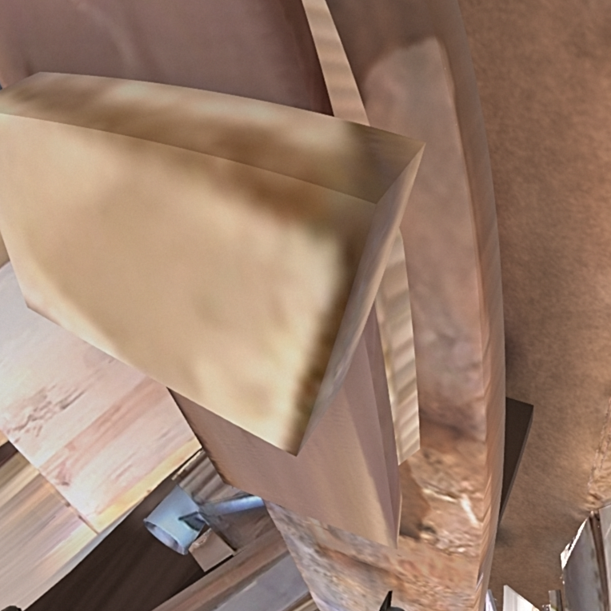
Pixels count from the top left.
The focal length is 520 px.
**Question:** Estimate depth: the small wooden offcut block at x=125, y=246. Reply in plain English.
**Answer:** 13.9 cm from the camera.

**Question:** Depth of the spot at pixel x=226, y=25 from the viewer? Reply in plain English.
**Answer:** Maybe 11.9 cm.

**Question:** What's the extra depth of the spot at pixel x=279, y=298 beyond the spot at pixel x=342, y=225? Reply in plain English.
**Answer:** It's 2.2 cm deeper.

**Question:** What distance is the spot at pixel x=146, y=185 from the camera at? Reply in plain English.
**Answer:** Roughly 11.8 cm from the viewpoint.

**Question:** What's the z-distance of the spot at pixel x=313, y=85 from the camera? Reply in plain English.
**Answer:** 12.9 cm, roughly.

